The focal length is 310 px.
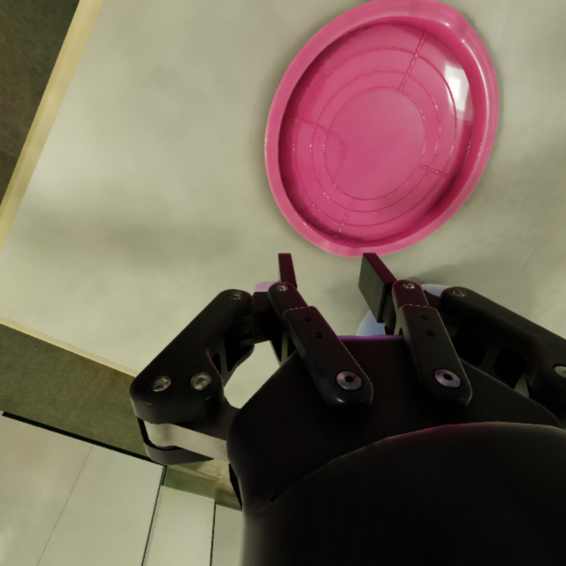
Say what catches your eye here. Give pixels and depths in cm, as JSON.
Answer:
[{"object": "pink plate", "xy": [371, 155], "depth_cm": 24.8}]

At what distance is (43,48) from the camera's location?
77.3 cm

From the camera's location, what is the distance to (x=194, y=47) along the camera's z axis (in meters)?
0.206

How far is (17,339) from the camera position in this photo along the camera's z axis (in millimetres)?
1175

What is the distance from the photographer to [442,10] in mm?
191

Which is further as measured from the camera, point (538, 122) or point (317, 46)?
point (538, 122)

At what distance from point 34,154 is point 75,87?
59 mm

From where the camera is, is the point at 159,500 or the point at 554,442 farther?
the point at 159,500

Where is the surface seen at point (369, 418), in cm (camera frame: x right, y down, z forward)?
(2.1, 3.3, 7.4)

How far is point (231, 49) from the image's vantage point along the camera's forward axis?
8.20 inches

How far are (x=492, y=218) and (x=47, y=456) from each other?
1783 mm

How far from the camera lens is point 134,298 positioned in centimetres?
29.3

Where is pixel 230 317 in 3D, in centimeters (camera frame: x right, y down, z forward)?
(-1.9, 1.2, 10.9)

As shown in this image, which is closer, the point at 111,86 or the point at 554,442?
the point at 554,442

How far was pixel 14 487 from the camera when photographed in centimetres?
118.9

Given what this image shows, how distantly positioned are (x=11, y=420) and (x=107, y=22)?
5.696 ft

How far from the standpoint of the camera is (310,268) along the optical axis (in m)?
0.295

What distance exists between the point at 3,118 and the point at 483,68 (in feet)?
3.705
